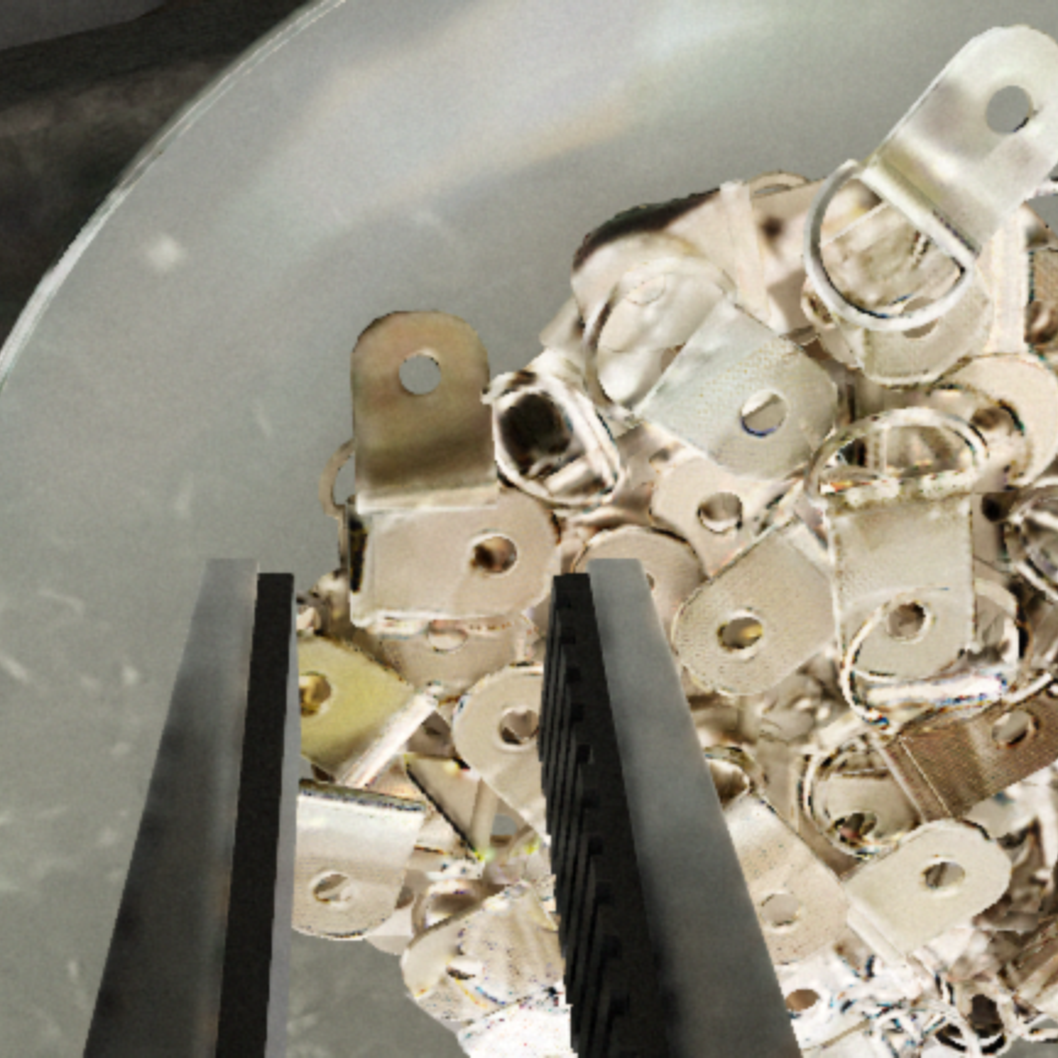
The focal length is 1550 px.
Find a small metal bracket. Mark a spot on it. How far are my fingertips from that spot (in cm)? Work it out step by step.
Where the fingertips would meet: pixel (421, 671), depth ≈ 13.4 cm
Small metal bracket: pixel (882, 890), depth ≈ 17.4 cm
Forward = object depth - fingertip depth = 17.4 - 13.4 = 4.0 cm
Right of the fingertips ≈ 5.3 cm
Down from the fingertips ≈ 2.8 cm
Total distance = sqrt(forward^2 + right^2 + down^2) = sqrt(4.0^2 + 5.3^2 + 2.8^2) = 7.2 cm
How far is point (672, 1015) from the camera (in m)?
0.095
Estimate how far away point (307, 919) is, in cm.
17.6
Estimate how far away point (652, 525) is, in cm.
16.5
